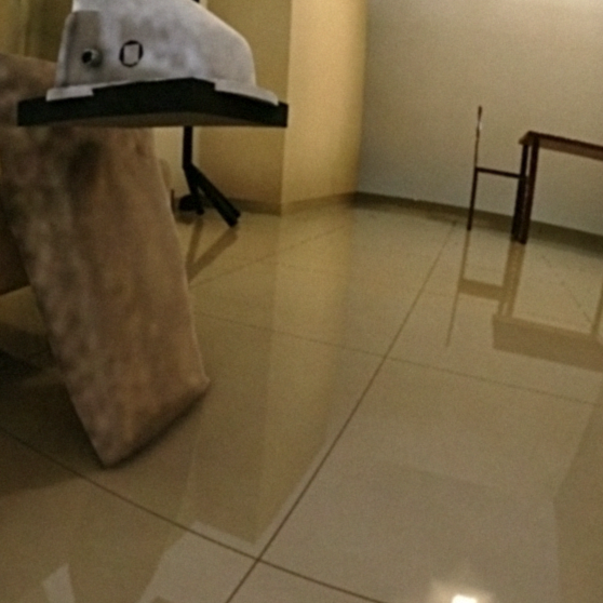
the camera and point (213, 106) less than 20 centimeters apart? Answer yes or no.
no
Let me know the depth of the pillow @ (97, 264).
49.7 centimeters
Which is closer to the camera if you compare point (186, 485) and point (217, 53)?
point (217, 53)
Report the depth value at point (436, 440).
68.6 centimeters
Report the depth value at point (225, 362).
88.2 centimeters
